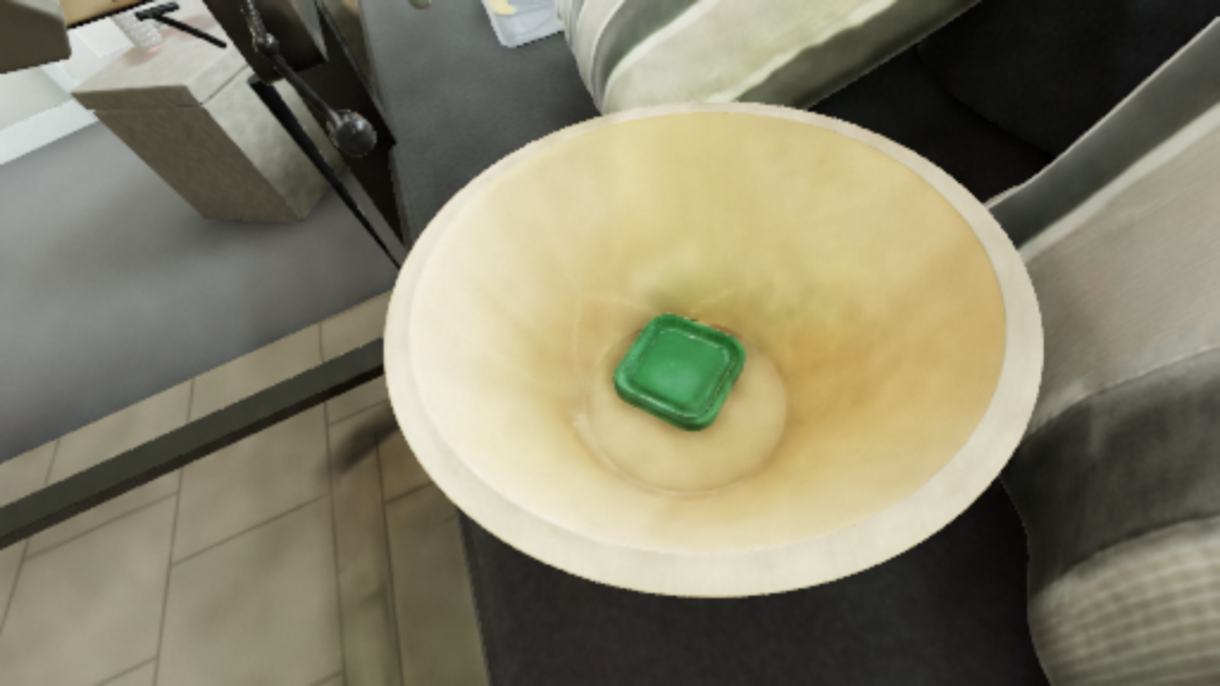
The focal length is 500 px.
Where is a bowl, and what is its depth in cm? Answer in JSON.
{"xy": [904, 391], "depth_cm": 26.3}
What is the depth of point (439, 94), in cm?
72.9
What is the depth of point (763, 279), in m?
0.376
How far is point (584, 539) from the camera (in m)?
0.182
